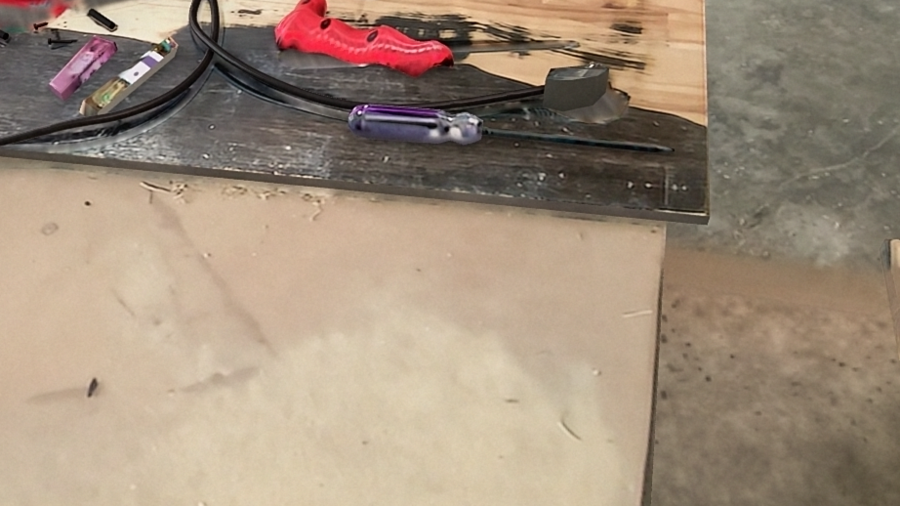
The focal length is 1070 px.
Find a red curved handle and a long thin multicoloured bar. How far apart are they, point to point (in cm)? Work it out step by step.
Red curved handle: at (329, 37), depth: about 85.6 cm
Long thin multicoloured bar: at (139, 75), depth: about 84.6 cm
Offset across the image: about 15.4 cm
Depth offset = 85.6 - 84.6 = 1.0 cm
Distance = sqrt(offset across the image^2 + depth offset^2) = sqrt(15.4^2 + 1.0^2) = 15.4 cm
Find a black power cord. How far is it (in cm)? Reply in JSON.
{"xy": [588, 92], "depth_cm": 80.9}
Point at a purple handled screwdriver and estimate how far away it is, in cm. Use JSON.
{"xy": [433, 127], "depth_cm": 78.6}
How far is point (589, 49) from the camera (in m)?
0.858
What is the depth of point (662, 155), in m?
0.790
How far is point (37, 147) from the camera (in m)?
0.818
